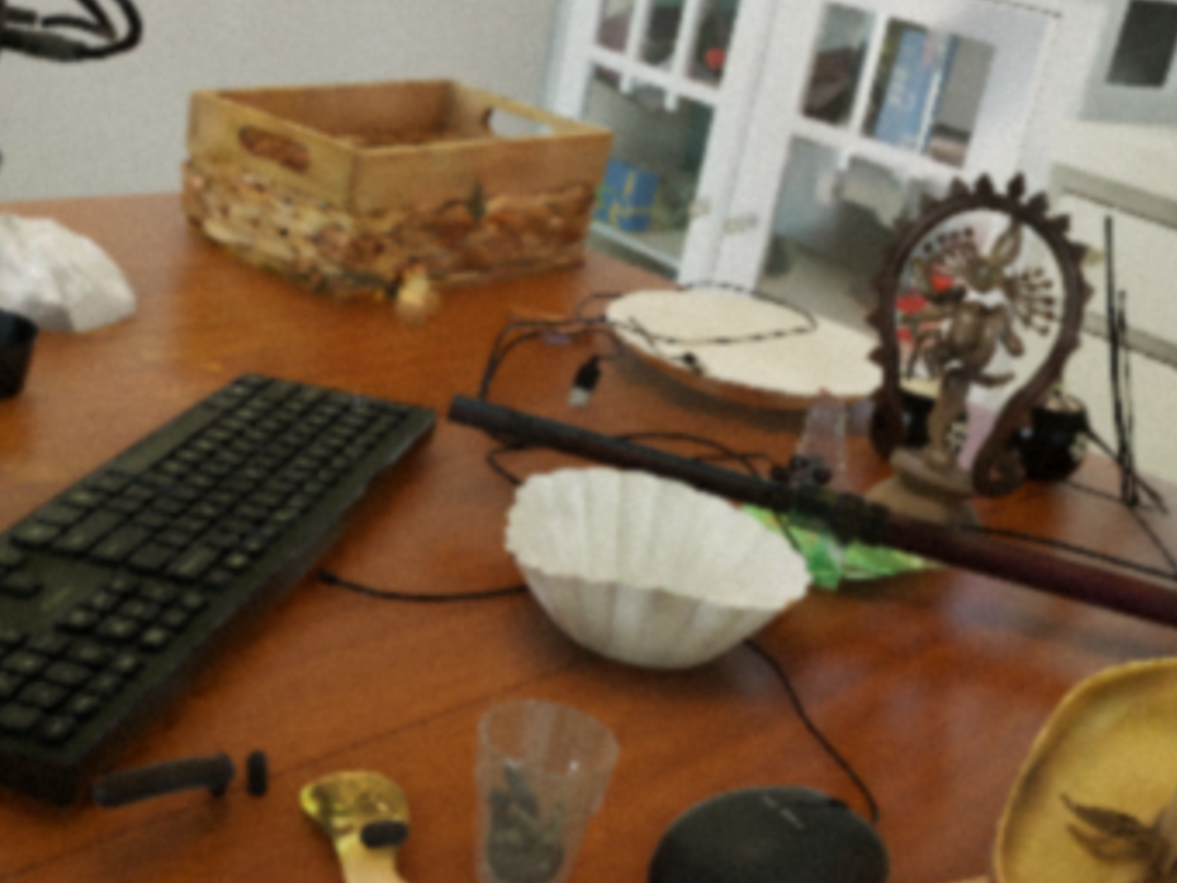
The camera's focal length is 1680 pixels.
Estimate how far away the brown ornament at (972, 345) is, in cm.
102.2
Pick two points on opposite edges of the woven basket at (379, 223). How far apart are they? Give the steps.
True size ≈ 35.1 cm
Edges: (180, 192), (595, 192)
Size in pixels = 595 - 180 = 415 px
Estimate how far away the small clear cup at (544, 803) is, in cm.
61.0
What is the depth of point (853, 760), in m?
0.76
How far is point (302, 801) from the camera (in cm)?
65.3
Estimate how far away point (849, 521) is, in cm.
91.7
